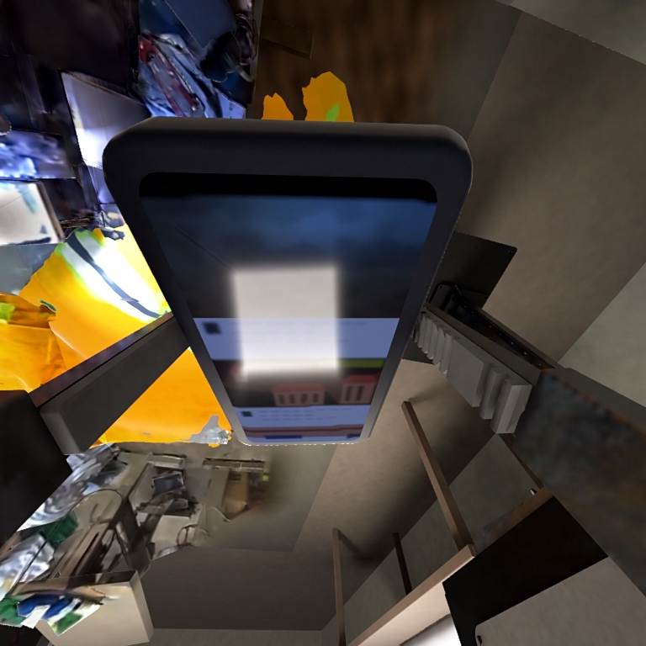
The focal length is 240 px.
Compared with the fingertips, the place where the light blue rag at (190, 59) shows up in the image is higher.
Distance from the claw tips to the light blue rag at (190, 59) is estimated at 36.2 centimetres.
